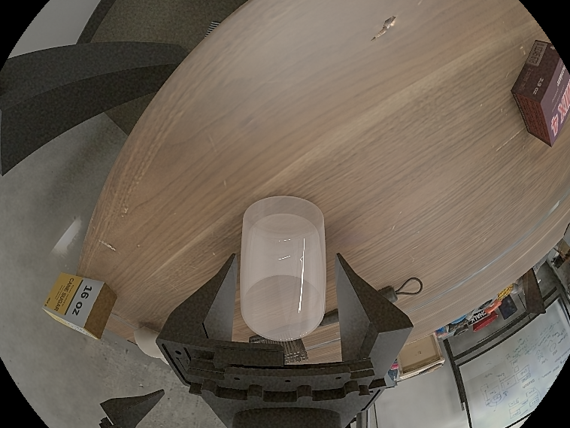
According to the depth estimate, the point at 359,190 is 6.8 inches from the camera.
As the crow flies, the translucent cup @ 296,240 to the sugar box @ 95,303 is 14.2 inches.
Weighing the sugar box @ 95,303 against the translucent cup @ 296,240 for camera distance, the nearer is the translucent cup.
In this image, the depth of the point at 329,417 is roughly 2.6 inches.
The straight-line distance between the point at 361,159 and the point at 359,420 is 36.8 inches.
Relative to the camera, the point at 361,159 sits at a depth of 6.1 inches.
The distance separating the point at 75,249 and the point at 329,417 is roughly 34.3 inches.
